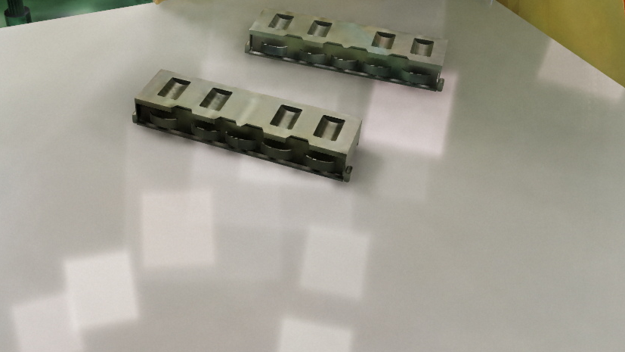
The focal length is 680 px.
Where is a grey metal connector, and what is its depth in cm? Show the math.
Location: (245, 118)
Opposite edges: (136, 96), (354, 150)
Size in pixels = sqrt((354 - 136)^2 + (150 - 96)^2) = 225 px
Actual size: about 11.6 cm
Depth = focal length * actual size / size in pixels = 680 * 11.6 / 225 = 35.1 cm
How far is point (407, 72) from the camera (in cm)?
38.9
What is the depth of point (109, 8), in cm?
188.7
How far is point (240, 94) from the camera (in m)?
0.36
